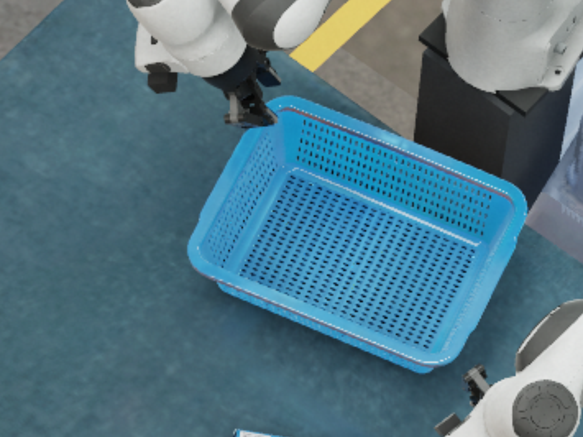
What is the depth value of the blue basket at pixel (289,128)?
Options: 15.3 feet | 26.9 feet | 8.7 feet | 4.9 feet
15.3 feet
i need the depth for point (12,373)
Options: 15.0 feet | 3.6 feet | 1.8 feet | 7.4 feet
15.0 feet
How far off is point (465,15) from whoever took this picture?
Options: 25.6 feet | 9.3 feet | 5.6 feet | 15.5 feet
15.5 feet
Guess how far point (385,303) is from the lens.
Options: 9.2 feet | 15.2 feet
15.2 feet
Please compute the straight-line distance between point (299,419) and the blue basket at pixel (289,128).
Options: 1.2 feet | 0.7 feet | 0.4 feet
1.2 feet
camera to point (163,38) distance pls
Options: 13.9 feet | 19.9 feet | 9.7 feet
13.9 feet
Compute the depth of point (299,419) in camera coordinates.
Options: 31.5 feet | 10.3 feet | 21.7 feet | 14.9 feet
14.9 feet
